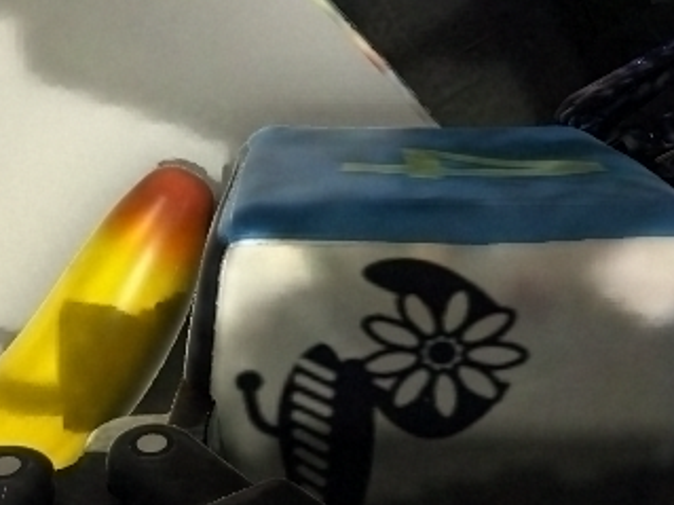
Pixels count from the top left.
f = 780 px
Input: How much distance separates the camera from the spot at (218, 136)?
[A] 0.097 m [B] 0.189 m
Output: [B] 0.189 m
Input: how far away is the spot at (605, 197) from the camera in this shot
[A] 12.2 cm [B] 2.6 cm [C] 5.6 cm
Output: [A] 12.2 cm
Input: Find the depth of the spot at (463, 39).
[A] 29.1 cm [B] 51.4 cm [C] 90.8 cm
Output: [C] 90.8 cm
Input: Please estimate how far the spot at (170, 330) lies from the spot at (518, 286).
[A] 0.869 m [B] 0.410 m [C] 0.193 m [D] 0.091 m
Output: [D] 0.091 m
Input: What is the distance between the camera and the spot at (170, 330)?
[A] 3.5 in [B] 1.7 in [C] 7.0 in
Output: [C] 7.0 in
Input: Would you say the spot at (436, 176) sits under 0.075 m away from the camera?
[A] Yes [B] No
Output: [B] No
